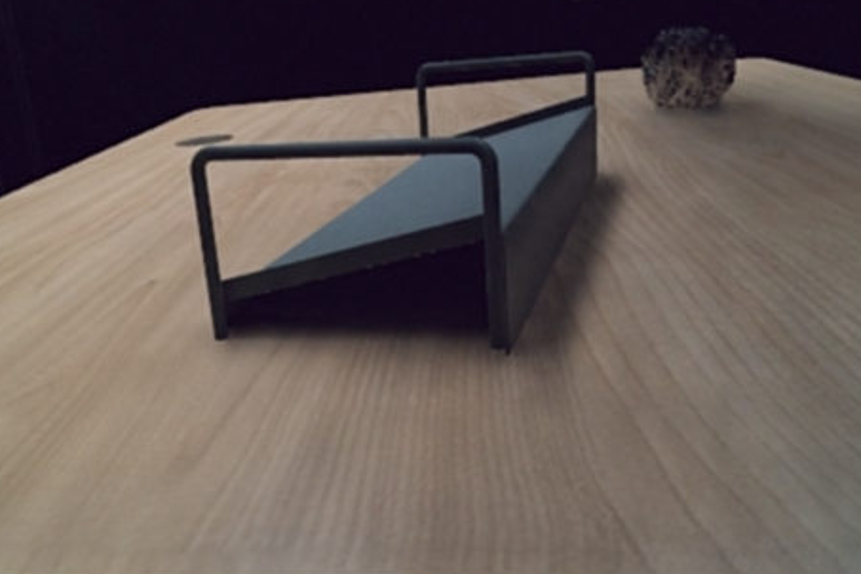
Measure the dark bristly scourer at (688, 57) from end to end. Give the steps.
Actual size ~ 5.7 cm
Edge pixels: (685, 26), (693, 108)
Size in the image = sqrt((693 - 685)**2 + (108 - 26)**2) = 82 px
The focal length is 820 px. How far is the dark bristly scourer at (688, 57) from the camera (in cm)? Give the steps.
Depth = focal length * actual size / size in the image = 820 * 5.7 / 82 = 57.0 cm
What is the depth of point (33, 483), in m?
0.189
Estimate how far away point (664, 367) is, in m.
0.211
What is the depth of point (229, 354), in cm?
24.9
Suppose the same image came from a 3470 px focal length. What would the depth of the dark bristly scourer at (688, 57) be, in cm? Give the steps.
Depth = focal length * actual size / size in the image = 3470 * 5.7 / 82 = 241.2 cm
